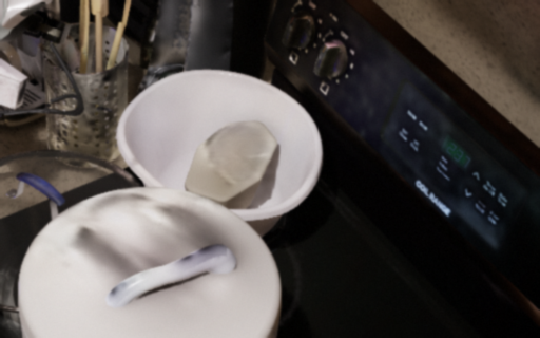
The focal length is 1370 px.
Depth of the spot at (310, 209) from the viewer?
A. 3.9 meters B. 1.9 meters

B. 1.9 meters

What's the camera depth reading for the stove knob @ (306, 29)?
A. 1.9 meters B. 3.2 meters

A. 1.9 meters

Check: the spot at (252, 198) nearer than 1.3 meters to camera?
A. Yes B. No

B. No

